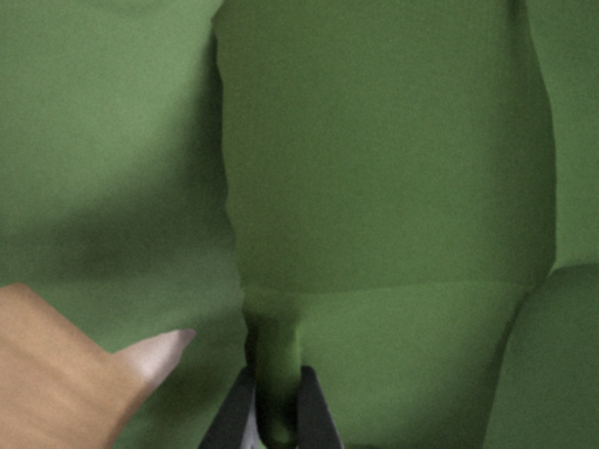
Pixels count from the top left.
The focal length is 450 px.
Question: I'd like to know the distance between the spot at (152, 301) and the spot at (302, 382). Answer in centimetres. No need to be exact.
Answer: Roughly 6 cm in a straight line.

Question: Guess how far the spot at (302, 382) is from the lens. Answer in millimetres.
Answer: About 90 mm.

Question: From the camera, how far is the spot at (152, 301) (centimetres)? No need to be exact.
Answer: Estimated at 13 cm.

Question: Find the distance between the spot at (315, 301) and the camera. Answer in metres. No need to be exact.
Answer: The depth is 0.09 m.

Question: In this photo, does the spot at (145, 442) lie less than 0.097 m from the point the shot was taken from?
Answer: nope

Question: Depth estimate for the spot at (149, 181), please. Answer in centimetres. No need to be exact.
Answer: It's 10 cm away.

